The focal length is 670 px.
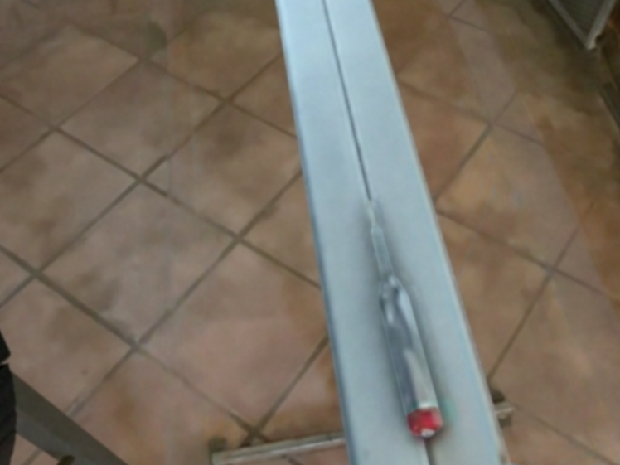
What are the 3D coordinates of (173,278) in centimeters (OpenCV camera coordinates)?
(-28.7, 9.7, 147.3)

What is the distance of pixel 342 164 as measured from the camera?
0.371 m

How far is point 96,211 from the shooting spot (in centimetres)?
160.5

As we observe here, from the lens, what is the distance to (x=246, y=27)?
1930 millimetres

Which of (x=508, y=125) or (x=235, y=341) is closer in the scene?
(x=235, y=341)

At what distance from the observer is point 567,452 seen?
1.157 meters

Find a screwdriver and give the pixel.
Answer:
(398, 323)

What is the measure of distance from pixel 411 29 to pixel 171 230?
87.7 centimetres

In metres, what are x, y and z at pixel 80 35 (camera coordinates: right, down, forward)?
(-0.654, -0.570, 1.988)

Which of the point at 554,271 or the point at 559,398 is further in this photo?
the point at 554,271

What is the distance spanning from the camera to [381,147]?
0.374 m

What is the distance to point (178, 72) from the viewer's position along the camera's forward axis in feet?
6.072

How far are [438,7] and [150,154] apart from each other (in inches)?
36.10

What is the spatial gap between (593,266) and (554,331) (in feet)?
0.600

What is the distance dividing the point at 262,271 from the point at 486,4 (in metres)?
1.055

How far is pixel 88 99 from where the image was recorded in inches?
71.93

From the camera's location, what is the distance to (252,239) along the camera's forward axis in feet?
4.938

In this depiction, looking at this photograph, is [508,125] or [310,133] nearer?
[310,133]
